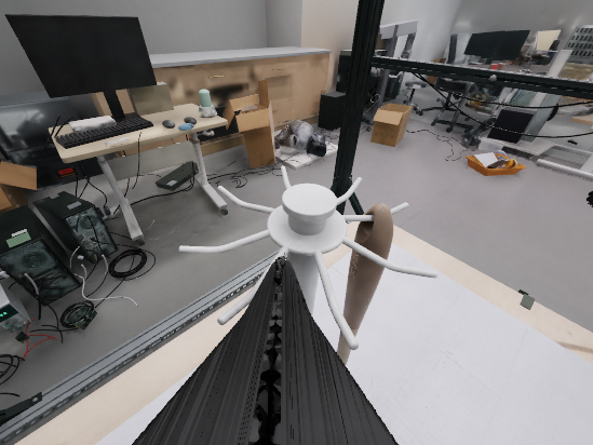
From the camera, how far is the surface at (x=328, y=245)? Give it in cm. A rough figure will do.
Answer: Around 11 centimetres.
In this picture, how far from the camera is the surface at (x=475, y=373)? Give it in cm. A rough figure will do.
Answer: I'd say 46 centimetres.
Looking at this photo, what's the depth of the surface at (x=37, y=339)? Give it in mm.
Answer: 1102 millimetres.
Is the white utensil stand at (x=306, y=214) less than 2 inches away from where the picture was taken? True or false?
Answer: False
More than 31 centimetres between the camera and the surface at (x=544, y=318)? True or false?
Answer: True
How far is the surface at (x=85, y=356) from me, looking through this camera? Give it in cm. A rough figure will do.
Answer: 106 centimetres from the camera.
